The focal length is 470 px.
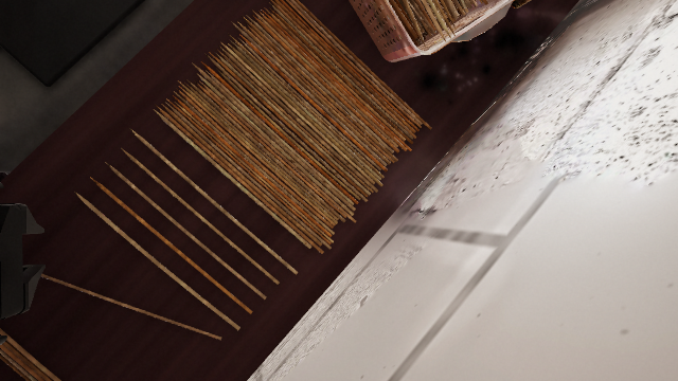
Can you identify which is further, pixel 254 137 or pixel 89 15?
pixel 89 15

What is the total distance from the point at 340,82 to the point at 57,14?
0.406 m

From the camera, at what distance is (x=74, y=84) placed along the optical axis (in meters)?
0.635

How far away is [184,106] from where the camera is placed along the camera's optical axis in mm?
496

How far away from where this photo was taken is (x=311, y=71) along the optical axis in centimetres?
52.3

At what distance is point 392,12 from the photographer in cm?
43.8

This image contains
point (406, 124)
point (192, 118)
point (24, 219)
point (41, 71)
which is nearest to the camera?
point (24, 219)

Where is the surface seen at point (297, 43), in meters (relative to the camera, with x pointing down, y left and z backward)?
(-0.164, 0.047, -0.522)

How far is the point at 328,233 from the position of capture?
520 mm

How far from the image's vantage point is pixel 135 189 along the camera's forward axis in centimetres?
48.4

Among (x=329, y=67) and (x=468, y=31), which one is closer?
(x=468, y=31)

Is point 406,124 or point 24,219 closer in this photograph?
point 24,219

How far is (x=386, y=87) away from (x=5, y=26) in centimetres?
50.6

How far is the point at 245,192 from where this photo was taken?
1.654 feet

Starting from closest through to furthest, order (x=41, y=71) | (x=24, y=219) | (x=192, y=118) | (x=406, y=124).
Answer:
1. (x=24, y=219)
2. (x=192, y=118)
3. (x=406, y=124)
4. (x=41, y=71)

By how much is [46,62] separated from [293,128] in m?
0.368

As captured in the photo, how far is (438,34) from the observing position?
55.3 cm

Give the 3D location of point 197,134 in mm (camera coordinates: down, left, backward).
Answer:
(-59, 151, -498)

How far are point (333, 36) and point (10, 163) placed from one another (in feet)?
1.540

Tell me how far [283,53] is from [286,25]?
3.2 cm

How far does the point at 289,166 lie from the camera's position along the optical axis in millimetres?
515

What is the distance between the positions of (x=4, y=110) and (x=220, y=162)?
34.1 cm

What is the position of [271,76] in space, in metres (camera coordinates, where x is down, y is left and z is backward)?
(-0.126, 0.075, -0.517)
